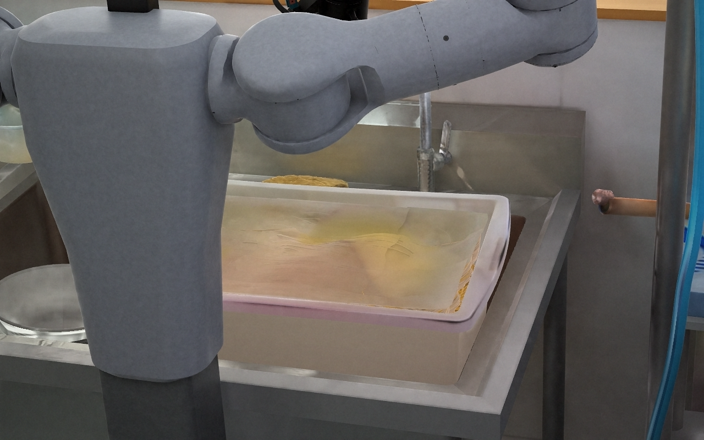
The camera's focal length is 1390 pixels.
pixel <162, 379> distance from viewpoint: 5 ft.
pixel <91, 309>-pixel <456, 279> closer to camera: Pixel <91, 309>.
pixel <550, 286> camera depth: 7 ft.
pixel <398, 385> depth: 6 ft.
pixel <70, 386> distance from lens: 6 ft.
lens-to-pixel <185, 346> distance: 5 ft.
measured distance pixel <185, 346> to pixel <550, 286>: 2 ft.
